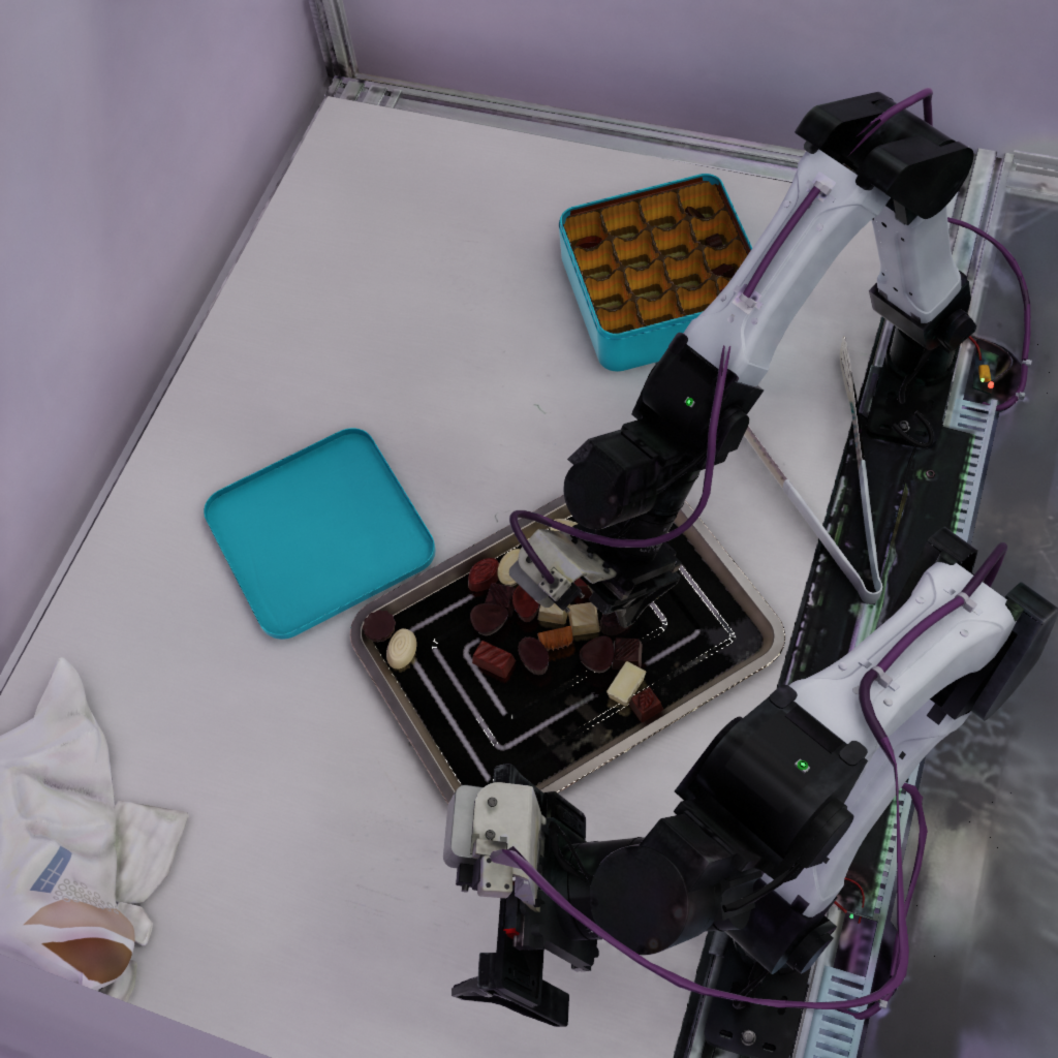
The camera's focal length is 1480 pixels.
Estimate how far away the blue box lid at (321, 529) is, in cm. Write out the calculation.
Actual size ≈ 18.7 cm
Endpoints: (234, 574), (402, 488)
Apparent size = √((402 − 234)² + (574 − 488)²) = 189 px
Distance = focal length × actual size ÷ apparent size = 1480 × 18.7 ÷ 189 = 146.4 cm
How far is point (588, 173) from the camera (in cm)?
169.5
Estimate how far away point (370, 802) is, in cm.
133.0
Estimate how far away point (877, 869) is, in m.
1.260
